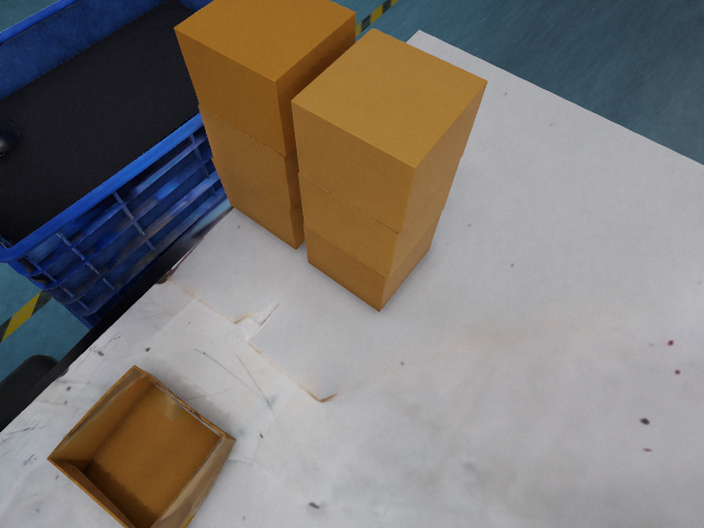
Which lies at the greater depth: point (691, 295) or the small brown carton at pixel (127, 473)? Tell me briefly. Farther: point (691, 295)
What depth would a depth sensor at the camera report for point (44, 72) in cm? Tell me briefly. Looks like 76.8 cm.
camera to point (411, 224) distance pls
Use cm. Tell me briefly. Roughly 48.7 cm.
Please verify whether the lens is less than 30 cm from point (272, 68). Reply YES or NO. NO
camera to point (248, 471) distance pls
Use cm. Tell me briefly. The camera is 53.3 cm from point (248, 471).
